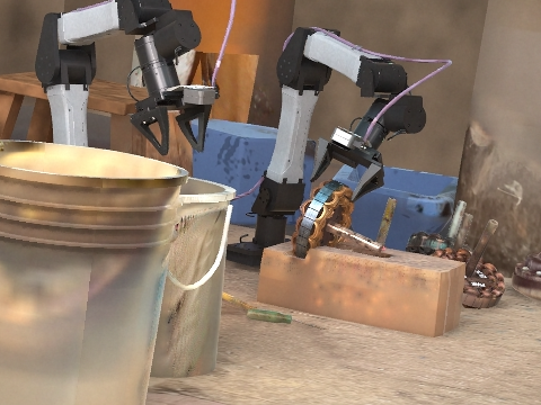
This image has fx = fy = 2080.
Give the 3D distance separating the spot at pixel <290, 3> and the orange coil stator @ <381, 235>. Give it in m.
1.40

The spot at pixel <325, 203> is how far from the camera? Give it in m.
3.82

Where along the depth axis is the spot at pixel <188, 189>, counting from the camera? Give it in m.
3.38

